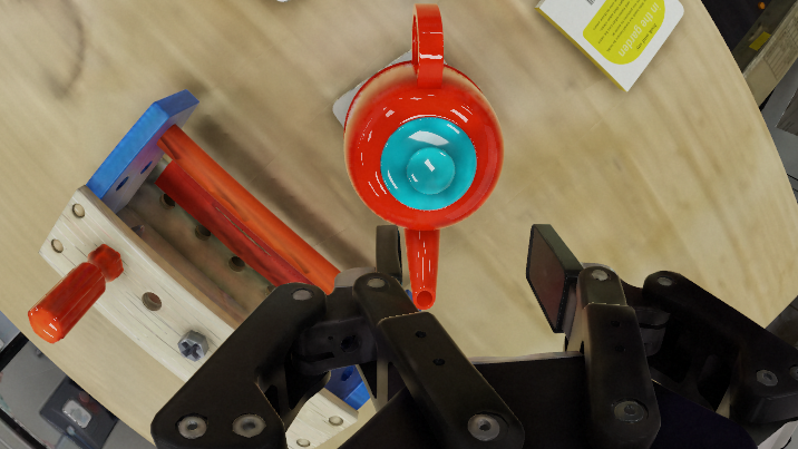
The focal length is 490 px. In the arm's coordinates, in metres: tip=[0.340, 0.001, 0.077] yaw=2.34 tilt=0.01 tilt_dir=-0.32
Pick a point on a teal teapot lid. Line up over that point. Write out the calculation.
Teal teapot lid: at (439, 146)
Going straight down, the gripper lands at: (434, 161)
Offset right in the image ≈ 0.004 m
Offset up in the image ≈ 0.006 m
Image right, in the arm's axes = (cos(yaw), sin(yaw)) = (cos(2.34), sin(2.34)) = (-0.696, 0.718)
Image up, in the arm's axes = (-sin(yaw), cos(yaw)) = (-0.718, -0.696)
Move = offset right × image right + offset up × image up = 0.004 × (-0.696, 0.718) + 0.006 × (-0.718, -0.696) = (-0.007, -0.001) m
New position = tip + move = (0.340, 0.001) + (-0.007, -0.001) = (0.333, 0.000) m
Distance to move = √((-0.007)² + (-0.001)²) = 0.007 m
Lined up already (within 0.02 m)? 0.007 < 0.02, so yes
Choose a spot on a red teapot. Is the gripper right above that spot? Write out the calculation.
Red teapot: at (450, 93)
Going straight down, the gripper lands at: (434, 161)
Offset right in the image ≈ 0.010 m
Offset up in the image ≈ 0.035 m
Image right, in the arm's axes = (cos(yaw), sin(yaw)) = (cos(2.34), sin(2.34)) = (-0.696, 0.718)
Image up, in the arm's axes = (-sin(yaw), cos(yaw)) = (-0.718, -0.696)
Move = offset right × image right + offset up × image up = 0.010 × (-0.696, 0.718) + 0.035 × (-0.718, -0.696) = (-0.032, -0.017) m
New position = tip + move = (0.340, 0.001) + (-0.032, -0.017) = (0.308, -0.016) m
Distance to move = √((-0.032)² + (-0.017)²) = 0.036 m
Lined up (within 0.02 m)? 0.036 ≥ 0.02, so no
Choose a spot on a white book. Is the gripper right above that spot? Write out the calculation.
White book: at (593, 6)
Going straight down, the gripper lands at: (434, 161)
Offset right in the image ≈ 0.131 m
Offset up in the image ≈ 0.094 m
Image right, in the arm's axes = (cos(yaw), sin(yaw)) = (cos(2.34), sin(2.34)) = (-0.696, 0.718)
Image up, in the arm's axes = (-sin(yaw), cos(yaw)) = (-0.718, -0.696)
Move = offset right × image right + offset up × image up = 0.131 × (-0.696, 0.718) + 0.094 × (-0.718, -0.696) = (-0.159, 0.029) m
New position = tip + move = (0.340, 0.001) + (-0.159, 0.029) = (0.181, 0.030) m
Distance to move = √((-0.159)² + 0.029²) = 0.162 m
Lined up (within 0.02 m)? 0.162 ≥ 0.02, so no
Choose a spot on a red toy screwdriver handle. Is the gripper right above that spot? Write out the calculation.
Red toy screwdriver handle: at (77, 284)
Going straight down, the gripper lands at: (434, 161)
Offset right in the image ≈ -0.200 m
Offset up in the image ≈ -0.057 m
Image right, in the arm's axes = (cos(yaw), sin(yaw)) = (cos(2.34), sin(2.34)) = (-0.696, 0.718)
Image up, in the arm's axes = (-sin(yaw), cos(yaw)) = (-0.718, -0.696)
Move = offset right × image right + offset up × image up = -0.200 × (-0.696, 0.718) + (-0.057) × (-0.718, -0.696) = (0.180, -0.104) m
New position = tip + move = (0.340, 0.001) + (0.180, -0.104) = (0.520, -0.103) m
Distance to move = √(0.180² + (-0.104)²) = 0.208 m
Lined up (within 0.02 m)? 0.208 ≥ 0.02, so no
